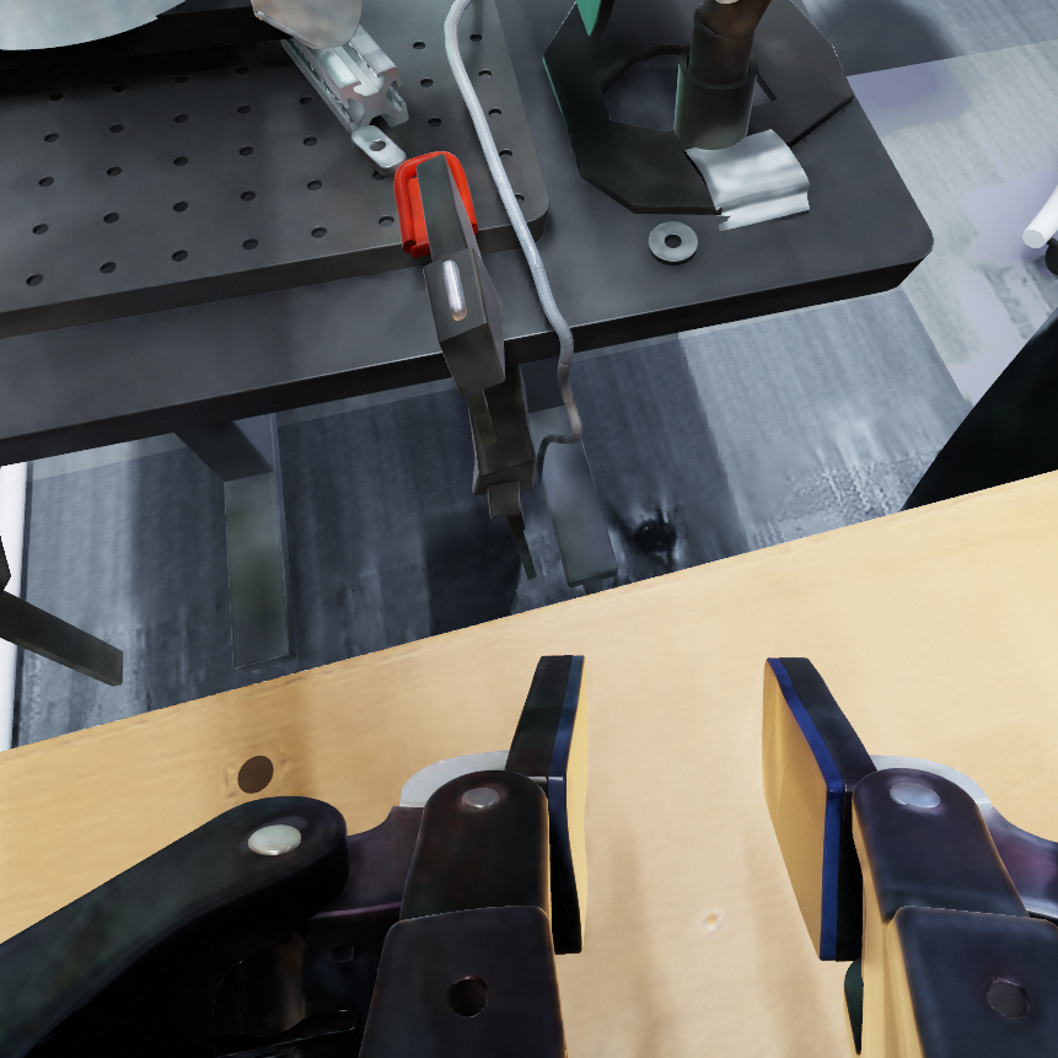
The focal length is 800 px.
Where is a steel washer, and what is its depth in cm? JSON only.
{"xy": [677, 231], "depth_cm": 32.0}
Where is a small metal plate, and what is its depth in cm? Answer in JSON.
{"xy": [369, 134], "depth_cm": 32.1}
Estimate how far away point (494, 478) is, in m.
0.33
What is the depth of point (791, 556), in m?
0.24
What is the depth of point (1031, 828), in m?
0.21
